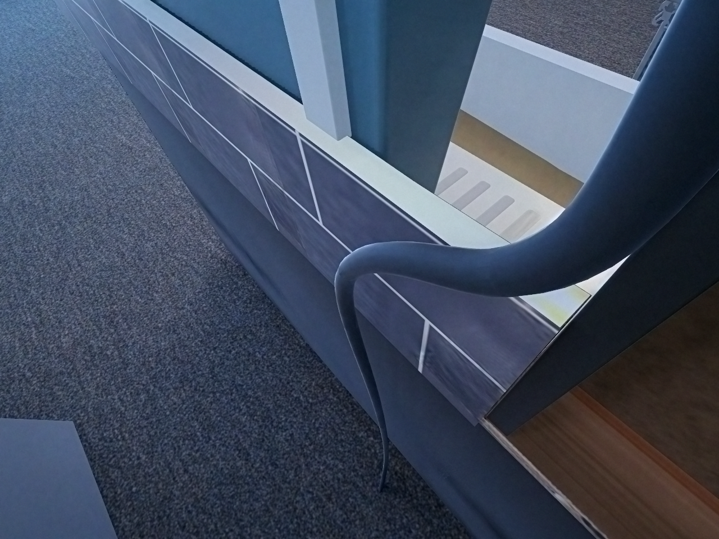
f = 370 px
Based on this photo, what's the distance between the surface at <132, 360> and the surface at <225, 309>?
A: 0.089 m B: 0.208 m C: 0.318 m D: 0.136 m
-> B
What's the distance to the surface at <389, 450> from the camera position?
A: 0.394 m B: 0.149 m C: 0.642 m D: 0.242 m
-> C
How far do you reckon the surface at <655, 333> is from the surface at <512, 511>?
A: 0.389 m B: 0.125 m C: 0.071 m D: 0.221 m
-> D
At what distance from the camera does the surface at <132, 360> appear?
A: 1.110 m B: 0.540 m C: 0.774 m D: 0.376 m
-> C
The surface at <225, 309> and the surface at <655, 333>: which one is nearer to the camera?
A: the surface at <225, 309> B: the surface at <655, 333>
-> B
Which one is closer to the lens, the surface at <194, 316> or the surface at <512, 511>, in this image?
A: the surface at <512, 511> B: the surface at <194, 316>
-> A
